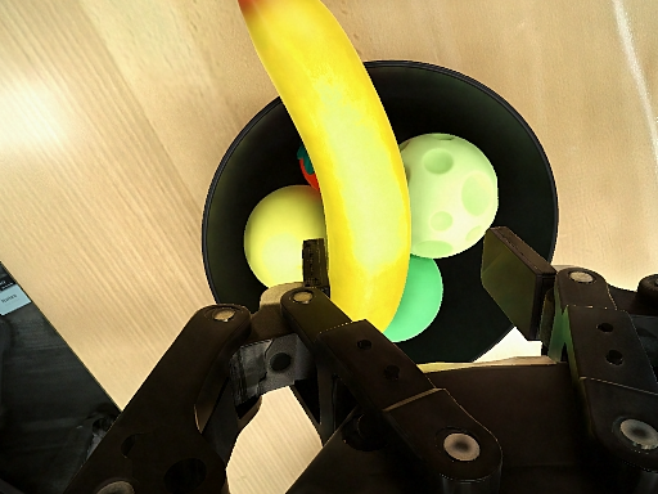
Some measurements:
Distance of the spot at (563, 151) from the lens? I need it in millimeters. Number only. 278
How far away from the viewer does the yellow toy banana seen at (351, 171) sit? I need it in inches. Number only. 6.8
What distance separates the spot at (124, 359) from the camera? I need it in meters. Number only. 0.309
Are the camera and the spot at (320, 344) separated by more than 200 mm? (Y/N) N.
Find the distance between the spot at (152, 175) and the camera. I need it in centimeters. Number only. 26.3
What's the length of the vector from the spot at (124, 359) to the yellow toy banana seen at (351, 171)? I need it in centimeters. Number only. 22.5
